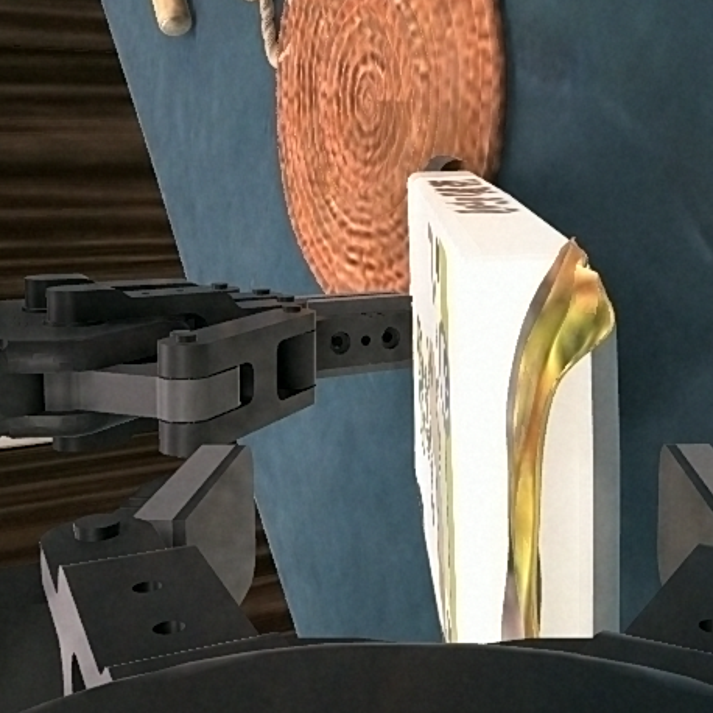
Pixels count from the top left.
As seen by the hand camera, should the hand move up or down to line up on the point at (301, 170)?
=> up
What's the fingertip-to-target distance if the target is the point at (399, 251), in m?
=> 0.204 metres
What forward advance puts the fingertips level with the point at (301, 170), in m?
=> 0.266 metres
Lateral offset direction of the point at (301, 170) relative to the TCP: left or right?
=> left
